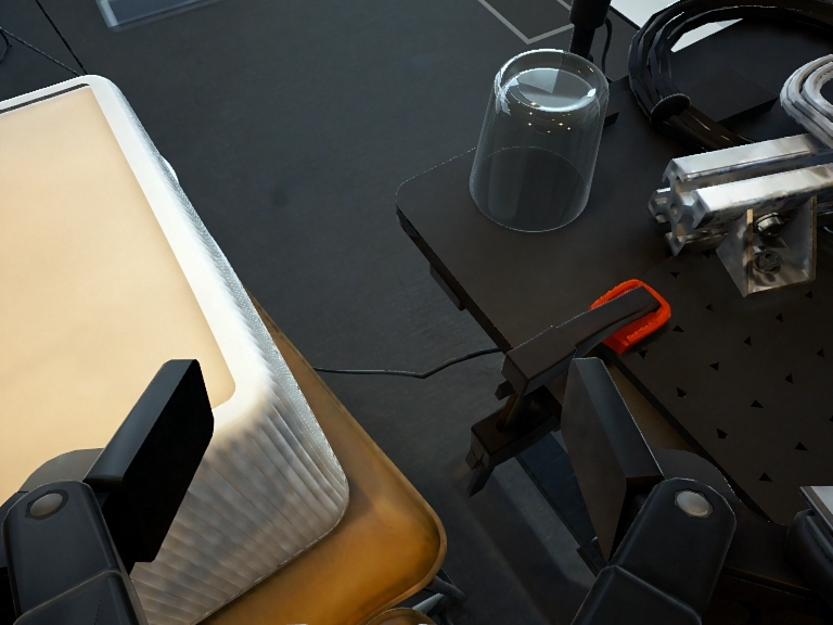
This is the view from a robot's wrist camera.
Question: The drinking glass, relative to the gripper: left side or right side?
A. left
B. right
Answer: B. right

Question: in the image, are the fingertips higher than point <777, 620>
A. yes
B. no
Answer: A. yes

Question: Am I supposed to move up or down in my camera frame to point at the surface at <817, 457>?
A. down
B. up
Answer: A. down

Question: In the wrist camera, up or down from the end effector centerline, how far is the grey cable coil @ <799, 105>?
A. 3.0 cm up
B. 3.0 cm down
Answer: A. 3.0 cm up

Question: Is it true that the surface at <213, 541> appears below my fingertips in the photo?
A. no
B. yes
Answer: B. yes

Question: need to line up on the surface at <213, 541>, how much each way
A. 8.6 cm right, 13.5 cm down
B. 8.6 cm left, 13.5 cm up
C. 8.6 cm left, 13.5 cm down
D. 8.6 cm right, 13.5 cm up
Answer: C. 8.6 cm left, 13.5 cm down

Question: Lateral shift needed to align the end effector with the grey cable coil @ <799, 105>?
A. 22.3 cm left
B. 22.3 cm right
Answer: B. 22.3 cm right

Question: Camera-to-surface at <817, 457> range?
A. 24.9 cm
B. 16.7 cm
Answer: A. 24.9 cm

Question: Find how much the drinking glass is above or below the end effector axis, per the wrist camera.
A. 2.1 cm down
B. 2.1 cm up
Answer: B. 2.1 cm up

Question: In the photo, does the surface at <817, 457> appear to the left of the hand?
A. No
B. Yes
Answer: A. No

